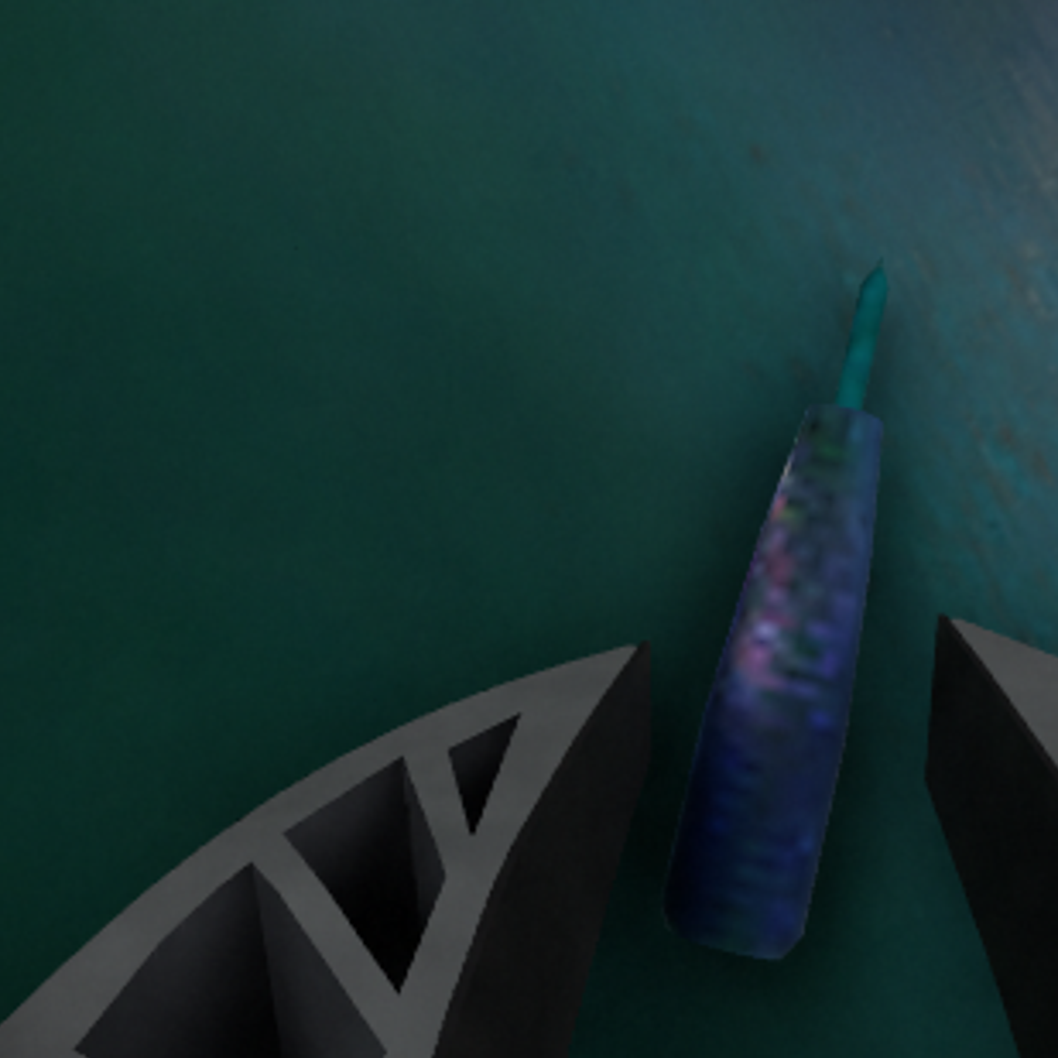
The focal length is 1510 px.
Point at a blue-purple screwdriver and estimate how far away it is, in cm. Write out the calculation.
Position in the image: (785, 686)
Endpoints: (723, 951), (877, 260)
Span in the image = √((877 - 723)² + (951 - 260)²) = 708 px
Actual span ≈ 6.0 cm
Distance from the camera = focal length · actual span / span in the image = 1510 · 6.0 / 708 = 12.8 cm
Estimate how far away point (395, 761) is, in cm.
9.6
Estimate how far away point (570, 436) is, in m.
0.136
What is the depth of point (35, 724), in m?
0.134
